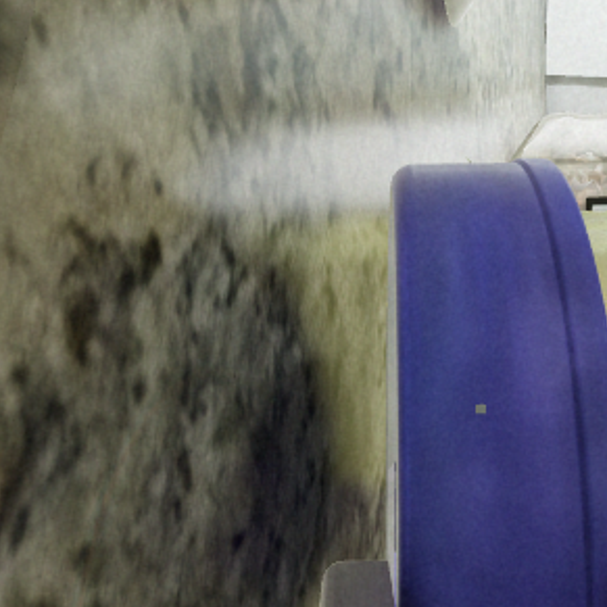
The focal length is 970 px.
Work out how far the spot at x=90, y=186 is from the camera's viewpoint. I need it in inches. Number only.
4.7
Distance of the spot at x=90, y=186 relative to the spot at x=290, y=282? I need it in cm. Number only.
6.2
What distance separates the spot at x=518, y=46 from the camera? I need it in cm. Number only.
38.9
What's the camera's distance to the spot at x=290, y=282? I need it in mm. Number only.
176
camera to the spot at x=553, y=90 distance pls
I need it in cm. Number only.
45.2
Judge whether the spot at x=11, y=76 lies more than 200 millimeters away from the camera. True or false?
False
